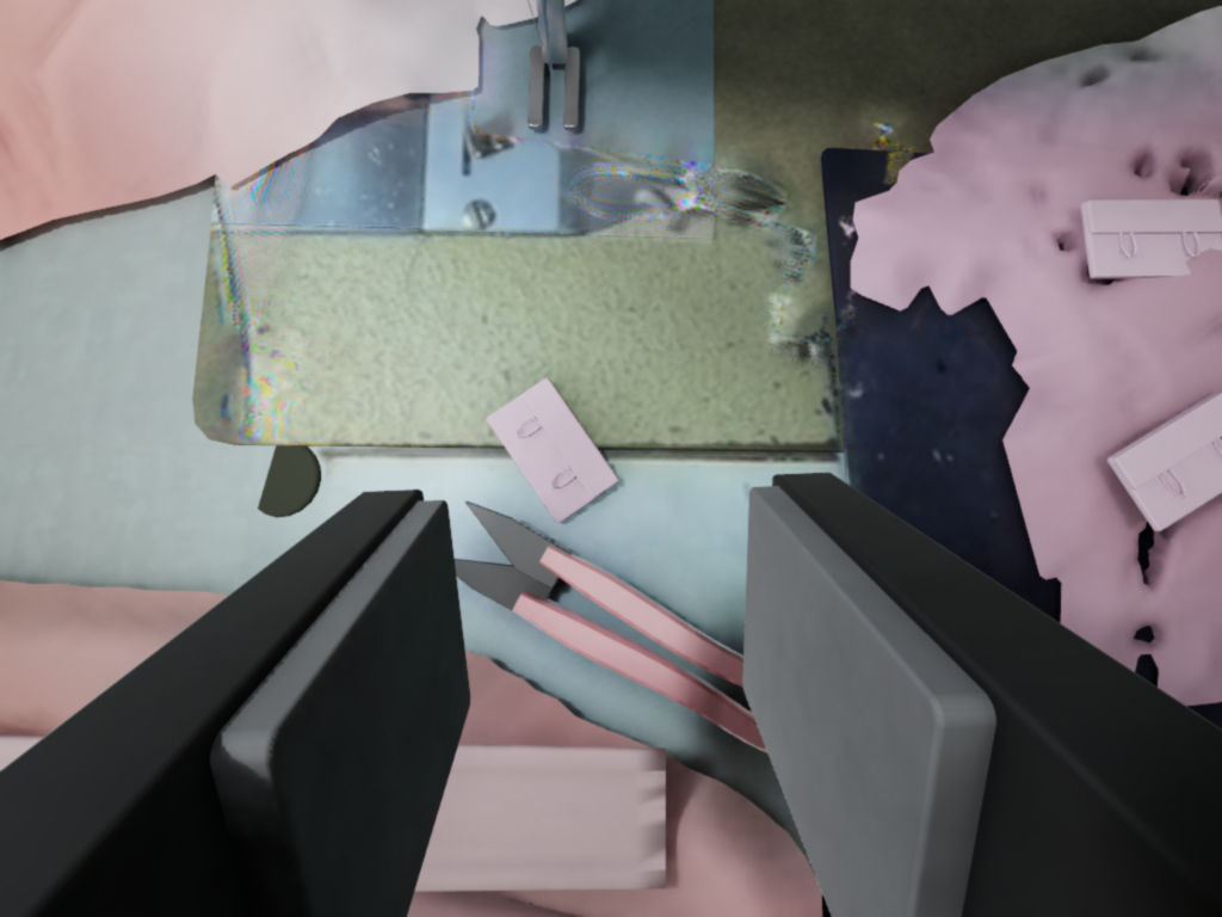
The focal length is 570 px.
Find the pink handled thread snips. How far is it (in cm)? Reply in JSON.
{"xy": [528, 561], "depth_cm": 14.1}
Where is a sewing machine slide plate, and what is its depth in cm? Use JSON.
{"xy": [347, 183], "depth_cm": 15.8}
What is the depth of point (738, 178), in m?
0.161
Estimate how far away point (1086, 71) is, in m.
0.160
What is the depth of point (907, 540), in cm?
4.6
